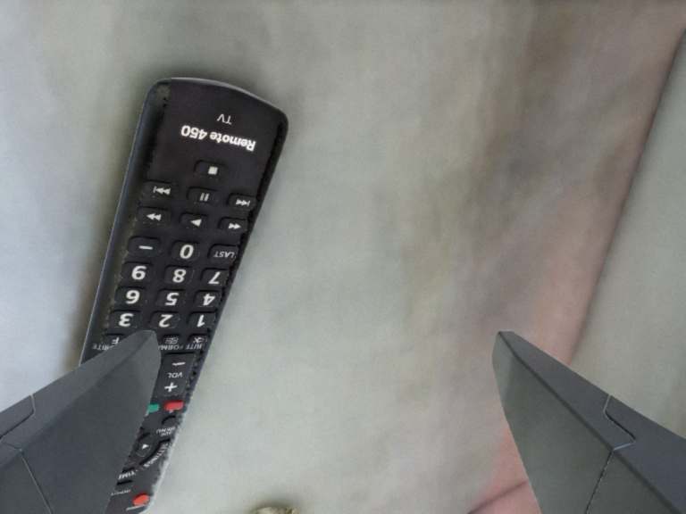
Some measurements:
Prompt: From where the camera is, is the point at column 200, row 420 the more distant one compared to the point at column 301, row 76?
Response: Yes

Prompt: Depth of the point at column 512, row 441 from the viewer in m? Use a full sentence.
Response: In this image, the depth of the point at column 512, row 441 is roughly 0.500 m.

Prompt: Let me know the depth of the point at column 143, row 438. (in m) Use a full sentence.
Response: Measured from the camera, the point at column 143, row 438 is 0.246 m away.

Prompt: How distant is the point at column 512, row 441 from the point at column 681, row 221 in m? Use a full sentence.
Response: Taking depth into account, the point at column 681, row 221 and the point at column 512, row 441 are 0.251 m apart.

